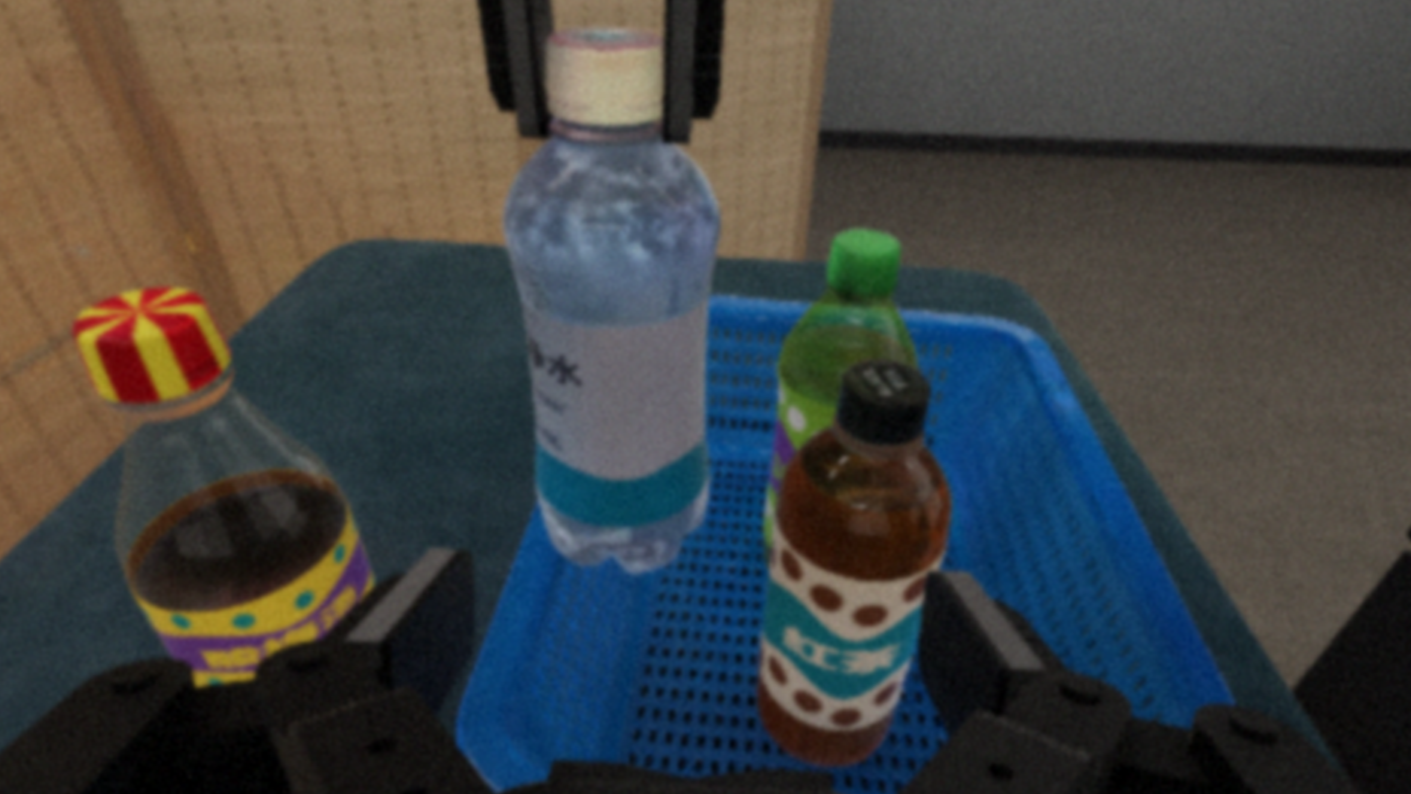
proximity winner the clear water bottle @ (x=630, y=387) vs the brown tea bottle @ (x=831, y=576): The clear water bottle
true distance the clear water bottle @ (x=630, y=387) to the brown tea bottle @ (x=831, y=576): 4.2 inches
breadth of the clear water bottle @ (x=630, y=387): 2.0 inches
